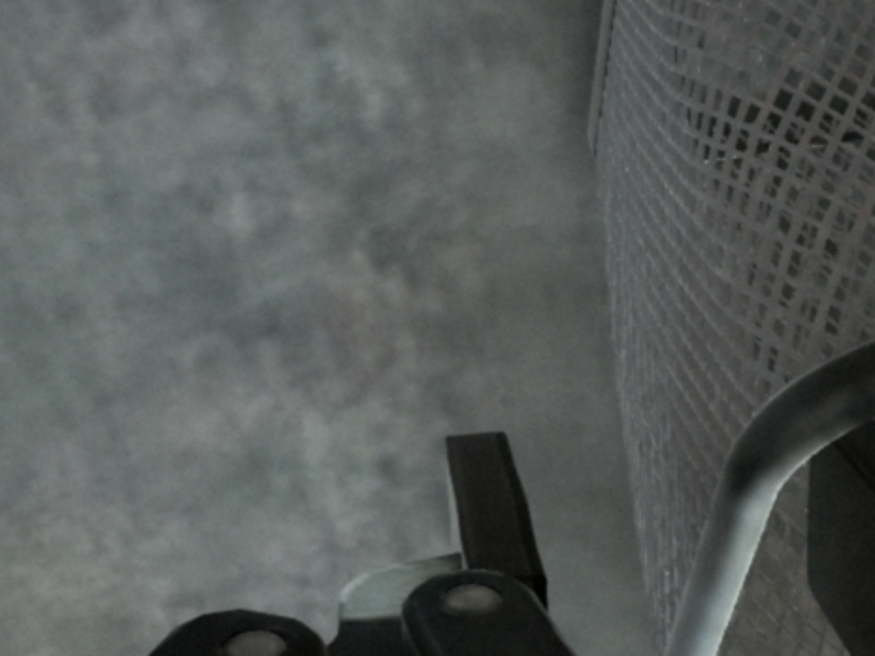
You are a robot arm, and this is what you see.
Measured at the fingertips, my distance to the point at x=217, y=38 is 9.6 cm.
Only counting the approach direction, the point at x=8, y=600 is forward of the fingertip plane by 8.7 cm.
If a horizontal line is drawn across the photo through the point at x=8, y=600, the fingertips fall above it.
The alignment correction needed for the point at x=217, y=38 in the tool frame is 5.6 cm to the left and 4.6 cm up.
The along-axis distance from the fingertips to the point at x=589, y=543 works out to 10.4 cm.
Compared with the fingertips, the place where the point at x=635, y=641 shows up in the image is lower.
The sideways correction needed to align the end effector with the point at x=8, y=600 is 10.0 cm to the left.
